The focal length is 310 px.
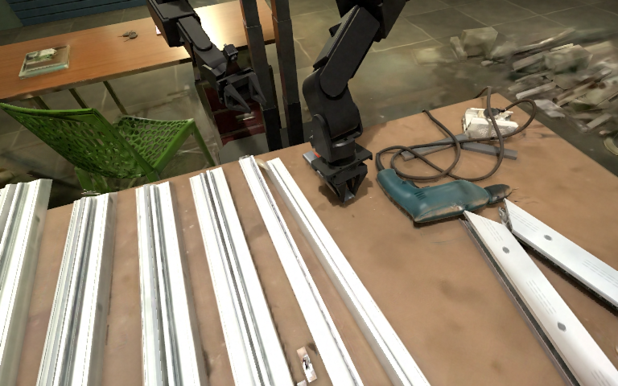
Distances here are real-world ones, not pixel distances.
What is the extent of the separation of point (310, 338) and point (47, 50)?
1629mm

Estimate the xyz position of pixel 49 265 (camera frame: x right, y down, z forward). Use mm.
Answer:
(-509, 143, 616)

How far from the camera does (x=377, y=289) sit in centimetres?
54.0

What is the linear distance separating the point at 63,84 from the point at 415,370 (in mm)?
1435

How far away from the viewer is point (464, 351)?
1.533 ft

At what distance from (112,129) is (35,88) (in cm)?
41.2

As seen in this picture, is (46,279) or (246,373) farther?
(46,279)

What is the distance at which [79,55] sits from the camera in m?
1.32

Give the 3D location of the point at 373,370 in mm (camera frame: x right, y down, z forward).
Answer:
(95, 260, 459)

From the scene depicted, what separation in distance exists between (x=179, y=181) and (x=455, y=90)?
83.21 inches

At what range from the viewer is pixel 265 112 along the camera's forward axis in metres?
1.16

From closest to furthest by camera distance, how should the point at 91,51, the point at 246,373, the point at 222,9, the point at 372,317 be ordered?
the point at 246,373 → the point at 372,317 → the point at 91,51 → the point at 222,9

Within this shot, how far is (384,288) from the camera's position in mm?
540

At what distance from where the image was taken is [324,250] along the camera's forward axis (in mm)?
537

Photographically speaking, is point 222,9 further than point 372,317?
Yes

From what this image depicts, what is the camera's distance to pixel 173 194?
703 mm

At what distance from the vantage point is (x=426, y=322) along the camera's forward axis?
49.9cm
